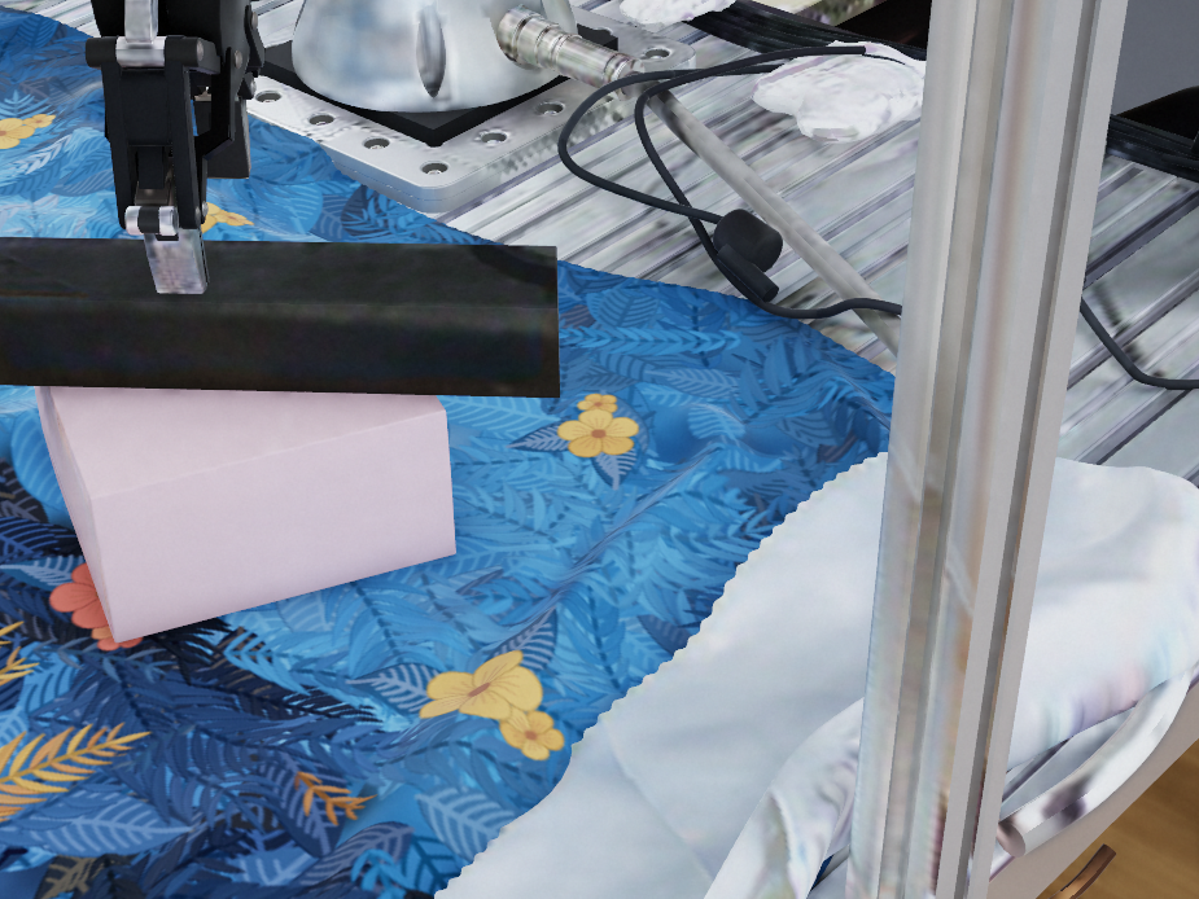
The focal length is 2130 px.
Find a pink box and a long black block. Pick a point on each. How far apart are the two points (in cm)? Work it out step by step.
Pink box: at (254, 512), depth ≈ 83.2 cm
Long black block: at (441, 316), depth ≈ 82.2 cm
Gap in the image plane ≈ 10.5 cm
Depth gap = 83.2 − 82.2 = 1.0 cm
Straight-line distance = √(gap in the image plane² + depth gap²) = √(10.5² + 1.0²) = 10.5 cm
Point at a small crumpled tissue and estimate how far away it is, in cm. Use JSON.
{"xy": [666, 3], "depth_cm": 123.6}
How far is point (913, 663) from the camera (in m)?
0.629
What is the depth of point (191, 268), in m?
0.804
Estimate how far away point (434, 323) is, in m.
0.824
